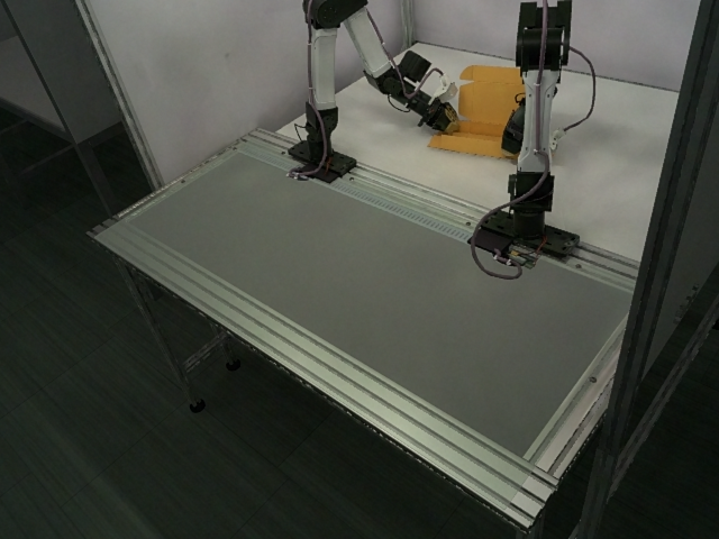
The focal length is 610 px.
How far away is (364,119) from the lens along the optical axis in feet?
5.843

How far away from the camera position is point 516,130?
4.665 ft

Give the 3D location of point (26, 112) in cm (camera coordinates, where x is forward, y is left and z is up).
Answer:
(218.3, 119.6, 56.3)

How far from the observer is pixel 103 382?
2.204 metres

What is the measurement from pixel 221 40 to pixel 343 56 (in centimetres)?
49.3

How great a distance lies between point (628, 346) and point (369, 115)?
1166 mm

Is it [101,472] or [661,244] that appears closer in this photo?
[661,244]

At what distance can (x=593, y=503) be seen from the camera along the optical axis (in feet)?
3.707

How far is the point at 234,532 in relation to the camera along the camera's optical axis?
171.7 centimetres

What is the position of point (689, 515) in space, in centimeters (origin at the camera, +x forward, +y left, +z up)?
(159.0, -85.4, -63.8)

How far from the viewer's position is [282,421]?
6.478 feet

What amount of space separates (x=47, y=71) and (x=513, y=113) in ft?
4.578

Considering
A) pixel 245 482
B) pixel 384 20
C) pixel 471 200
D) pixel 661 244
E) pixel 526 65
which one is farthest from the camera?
pixel 384 20

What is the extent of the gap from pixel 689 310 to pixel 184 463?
1.745 m

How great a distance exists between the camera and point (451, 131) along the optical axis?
1657 mm

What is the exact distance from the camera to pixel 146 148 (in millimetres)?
1588

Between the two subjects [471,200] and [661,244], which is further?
[471,200]

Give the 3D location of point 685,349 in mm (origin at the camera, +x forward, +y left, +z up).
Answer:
(1740, -925, -227)

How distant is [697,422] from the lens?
1.782 metres

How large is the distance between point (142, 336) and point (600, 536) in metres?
1.709

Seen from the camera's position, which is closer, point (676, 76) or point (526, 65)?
point (526, 65)

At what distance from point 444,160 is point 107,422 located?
4.687 feet

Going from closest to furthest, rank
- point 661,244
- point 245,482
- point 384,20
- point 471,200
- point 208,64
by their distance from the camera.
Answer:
point 661,244 → point 471,200 → point 208,64 → point 245,482 → point 384,20
